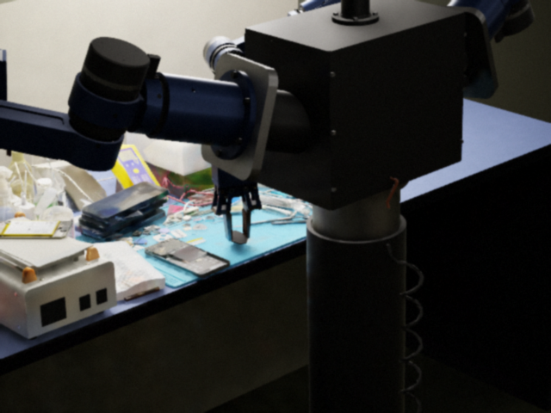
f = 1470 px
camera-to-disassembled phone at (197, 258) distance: 2.75 m
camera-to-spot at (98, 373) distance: 3.43 m
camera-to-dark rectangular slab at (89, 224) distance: 2.84 m
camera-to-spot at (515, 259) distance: 3.61 m
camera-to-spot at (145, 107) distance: 2.00 m
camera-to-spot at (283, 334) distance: 3.83 m
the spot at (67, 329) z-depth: 2.51 m
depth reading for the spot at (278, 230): 2.87 m
